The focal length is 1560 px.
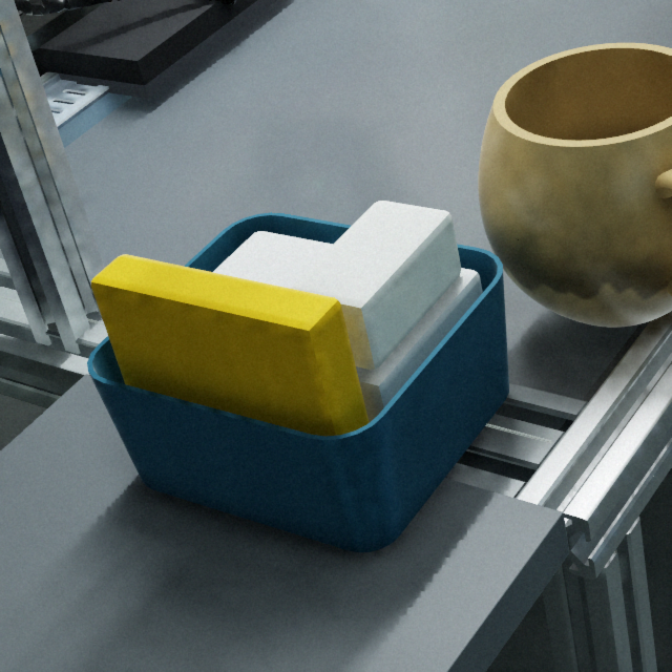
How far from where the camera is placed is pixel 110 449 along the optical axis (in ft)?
2.039

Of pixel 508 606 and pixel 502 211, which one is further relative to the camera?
pixel 502 211

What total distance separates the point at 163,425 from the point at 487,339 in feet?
0.399

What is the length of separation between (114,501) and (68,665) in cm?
8.2

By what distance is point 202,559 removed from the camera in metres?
0.559

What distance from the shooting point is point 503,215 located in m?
0.589

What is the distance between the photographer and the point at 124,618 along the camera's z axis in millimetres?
542

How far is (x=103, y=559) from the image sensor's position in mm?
569

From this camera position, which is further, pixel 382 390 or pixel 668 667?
pixel 668 667

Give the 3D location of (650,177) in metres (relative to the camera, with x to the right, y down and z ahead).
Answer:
(0.113, -0.057, 0.559)

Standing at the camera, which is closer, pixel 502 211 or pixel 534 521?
pixel 534 521

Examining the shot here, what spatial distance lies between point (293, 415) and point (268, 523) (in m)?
0.057

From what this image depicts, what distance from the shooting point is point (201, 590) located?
21.49 inches

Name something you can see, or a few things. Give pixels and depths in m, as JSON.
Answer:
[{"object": "dark blue open box", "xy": [365, 504], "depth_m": 0.529}, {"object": "small white block", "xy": [390, 274], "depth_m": 0.532}]

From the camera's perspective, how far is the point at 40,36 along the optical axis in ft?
3.040

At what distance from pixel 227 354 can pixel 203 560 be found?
8.2 centimetres

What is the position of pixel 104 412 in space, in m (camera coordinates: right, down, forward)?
(-0.096, 0.031, 0.643)

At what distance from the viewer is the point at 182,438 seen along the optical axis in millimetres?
556
